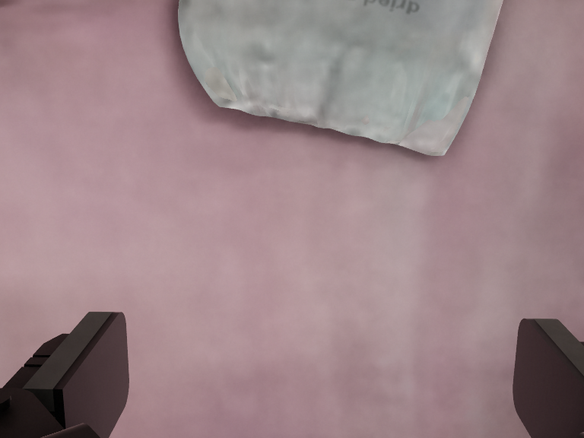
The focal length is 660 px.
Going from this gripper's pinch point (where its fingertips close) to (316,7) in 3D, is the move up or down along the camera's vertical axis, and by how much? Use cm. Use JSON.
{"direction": "up", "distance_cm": 9.0}

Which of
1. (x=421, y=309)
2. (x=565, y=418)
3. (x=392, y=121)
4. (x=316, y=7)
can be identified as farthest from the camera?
(x=421, y=309)

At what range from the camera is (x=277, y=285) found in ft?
0.80

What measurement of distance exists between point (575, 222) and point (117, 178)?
0.16 meters

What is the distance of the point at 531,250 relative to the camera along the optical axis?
23.6 cm

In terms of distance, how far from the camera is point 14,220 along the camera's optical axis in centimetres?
23.7

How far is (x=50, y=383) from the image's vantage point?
10.8 centimetres

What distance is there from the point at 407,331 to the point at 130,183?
116 mm

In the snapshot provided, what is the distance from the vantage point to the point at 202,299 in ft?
0.80

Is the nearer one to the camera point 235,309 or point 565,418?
point 565,418

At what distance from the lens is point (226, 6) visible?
0.19 meters

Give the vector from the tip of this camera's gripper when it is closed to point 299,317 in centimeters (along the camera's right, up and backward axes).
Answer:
(-0.4, -0.8, -9.6)

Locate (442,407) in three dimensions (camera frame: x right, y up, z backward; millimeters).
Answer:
(59, -73, -255)

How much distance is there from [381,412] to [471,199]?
91mm

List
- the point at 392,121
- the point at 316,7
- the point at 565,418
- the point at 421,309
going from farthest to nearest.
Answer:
1. the point at 421,309
2. the point at 392,121
3. the point at 316,7
4. the point at 565,418

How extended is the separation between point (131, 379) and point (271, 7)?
0.15 meters

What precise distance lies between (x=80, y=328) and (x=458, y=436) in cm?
17.9

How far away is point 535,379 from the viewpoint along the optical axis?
0.13 m

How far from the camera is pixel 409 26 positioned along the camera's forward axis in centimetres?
19.6

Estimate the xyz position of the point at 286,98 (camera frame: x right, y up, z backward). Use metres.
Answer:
(-0.002, 0.038, -0.206)

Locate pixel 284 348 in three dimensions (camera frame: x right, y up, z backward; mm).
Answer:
(-3, -49, -250)

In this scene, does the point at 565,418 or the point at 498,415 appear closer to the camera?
the point at 565,418

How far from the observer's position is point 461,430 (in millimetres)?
258

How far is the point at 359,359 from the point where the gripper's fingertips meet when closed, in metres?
0.10

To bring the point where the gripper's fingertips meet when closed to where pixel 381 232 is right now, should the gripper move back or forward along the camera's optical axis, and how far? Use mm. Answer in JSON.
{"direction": "forward", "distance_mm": 86}

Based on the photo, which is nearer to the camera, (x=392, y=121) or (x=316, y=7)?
(x=316, y=7)

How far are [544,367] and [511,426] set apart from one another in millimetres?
146
